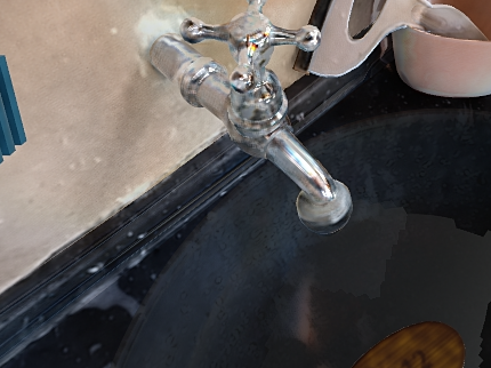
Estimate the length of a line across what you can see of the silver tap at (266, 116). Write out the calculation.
Real size ≈ 3.1 cm
Endpoints: (237, 146), (286, 98)
Apparent size = sqrt((286 - 237)^2 + (146 - 98)^2) = 69 px
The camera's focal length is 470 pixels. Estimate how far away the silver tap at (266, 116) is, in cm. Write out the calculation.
Depth = focal length * real size / apparent size = 470 * 3.1 / 69 = 21.1 cm
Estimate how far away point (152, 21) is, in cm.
23.2
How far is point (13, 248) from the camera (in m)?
0.248
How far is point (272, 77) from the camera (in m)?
0.188
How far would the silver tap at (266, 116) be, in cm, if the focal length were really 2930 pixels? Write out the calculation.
Depth = focal length * real size / apparent size = 2930 * 3.1 / 69 = 131.6 cm
